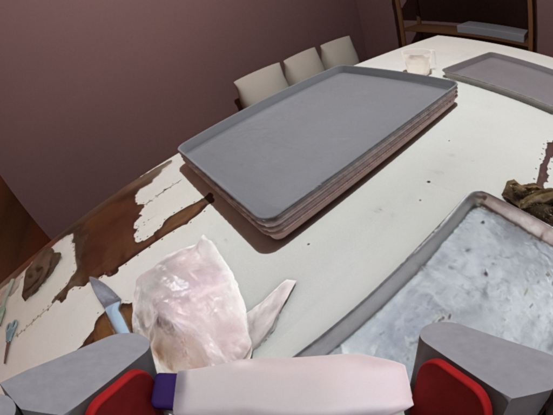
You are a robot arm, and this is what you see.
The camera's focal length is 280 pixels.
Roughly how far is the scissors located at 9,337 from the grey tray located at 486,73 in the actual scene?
Just about 164.8 cm.
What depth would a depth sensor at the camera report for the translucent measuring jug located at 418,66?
The depth is 80.6 cm.
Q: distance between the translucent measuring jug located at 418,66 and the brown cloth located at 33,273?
Close to 134.1 cm.
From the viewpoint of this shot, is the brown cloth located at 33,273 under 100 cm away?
Yes
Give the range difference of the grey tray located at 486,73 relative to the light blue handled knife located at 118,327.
About 37.0 cm further away.
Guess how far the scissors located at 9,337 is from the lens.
41.7 cm, roughly.
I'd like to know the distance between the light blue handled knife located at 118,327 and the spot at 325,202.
I get 40.0 cm.
